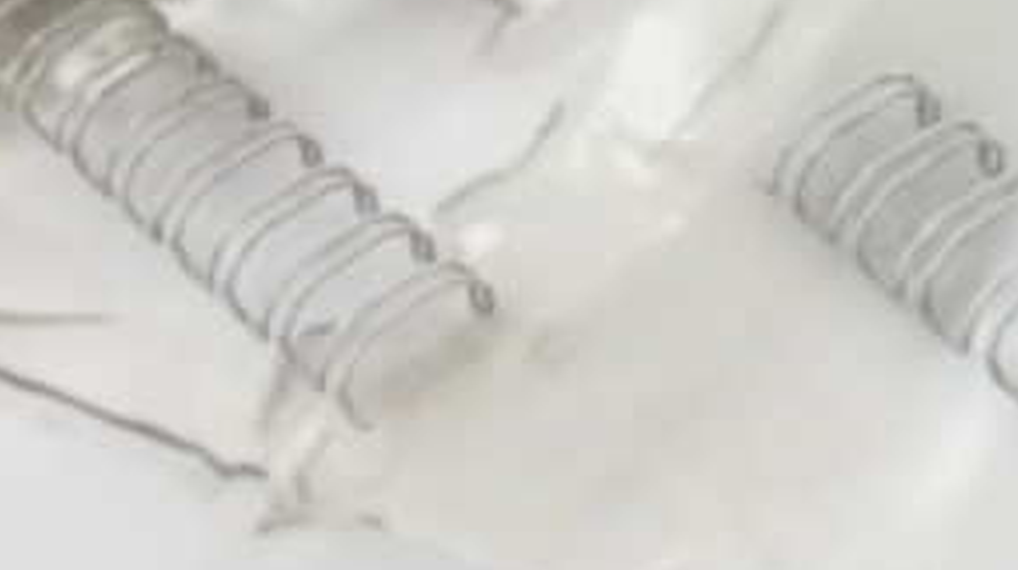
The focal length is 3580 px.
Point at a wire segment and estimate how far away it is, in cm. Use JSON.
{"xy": [418, 232], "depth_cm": 32.8}
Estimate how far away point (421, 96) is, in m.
0.351
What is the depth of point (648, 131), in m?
0.342
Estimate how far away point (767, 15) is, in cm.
35.1
